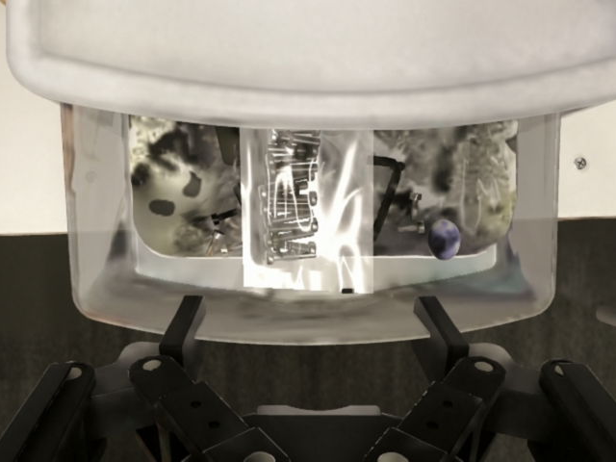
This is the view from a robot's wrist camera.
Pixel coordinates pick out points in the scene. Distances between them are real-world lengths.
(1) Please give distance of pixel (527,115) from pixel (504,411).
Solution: About 8.3 cm.
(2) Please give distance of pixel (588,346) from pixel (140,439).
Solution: About 120.9 cm.
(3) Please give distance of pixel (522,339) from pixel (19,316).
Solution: About 108.0 cm.
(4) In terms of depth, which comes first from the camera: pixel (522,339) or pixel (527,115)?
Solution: Pixel (527,115).
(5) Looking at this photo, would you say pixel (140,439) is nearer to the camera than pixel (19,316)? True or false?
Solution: True.
